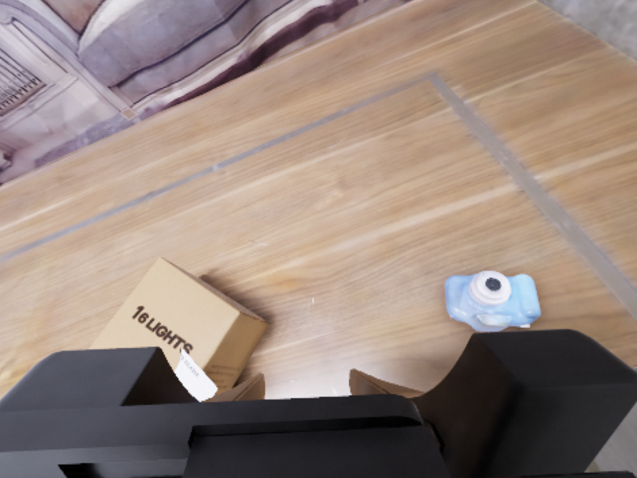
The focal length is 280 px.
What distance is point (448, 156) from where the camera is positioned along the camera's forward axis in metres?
0.435

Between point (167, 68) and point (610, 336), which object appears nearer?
point (610, 336)

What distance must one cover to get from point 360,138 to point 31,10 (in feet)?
2.073

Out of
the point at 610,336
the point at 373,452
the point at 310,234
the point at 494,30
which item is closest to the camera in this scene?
the point at 373,452

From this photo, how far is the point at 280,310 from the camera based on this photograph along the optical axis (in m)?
0.378

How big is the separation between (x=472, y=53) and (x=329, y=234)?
0.422 metres

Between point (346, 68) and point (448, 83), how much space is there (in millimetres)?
203

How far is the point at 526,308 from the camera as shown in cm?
29.4

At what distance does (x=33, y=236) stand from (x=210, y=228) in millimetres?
457

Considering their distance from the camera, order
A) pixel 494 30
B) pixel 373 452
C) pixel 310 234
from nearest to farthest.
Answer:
pixel 373 452
pixel 310 234
pixel 494 30

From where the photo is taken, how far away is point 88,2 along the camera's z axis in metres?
0.494

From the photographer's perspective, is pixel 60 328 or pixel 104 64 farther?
pixel 104 64

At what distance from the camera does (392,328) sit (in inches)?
13.33

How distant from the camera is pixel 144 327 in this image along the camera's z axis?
1.015 feet

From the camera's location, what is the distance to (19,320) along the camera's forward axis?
47.6 centimetres

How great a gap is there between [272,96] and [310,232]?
35.6 centimetres

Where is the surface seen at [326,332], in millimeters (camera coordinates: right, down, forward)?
(8, 118, 352)

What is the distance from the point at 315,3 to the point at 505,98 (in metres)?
0.441

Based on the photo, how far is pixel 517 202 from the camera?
1.244ft

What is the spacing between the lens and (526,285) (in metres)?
0.303

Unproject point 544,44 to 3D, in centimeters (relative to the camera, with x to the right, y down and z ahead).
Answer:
(36.4, -31.6, 49.6)

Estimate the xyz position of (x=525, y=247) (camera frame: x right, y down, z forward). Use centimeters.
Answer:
(24.1, 1.1, 35.1)

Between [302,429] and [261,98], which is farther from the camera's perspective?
[261,98]
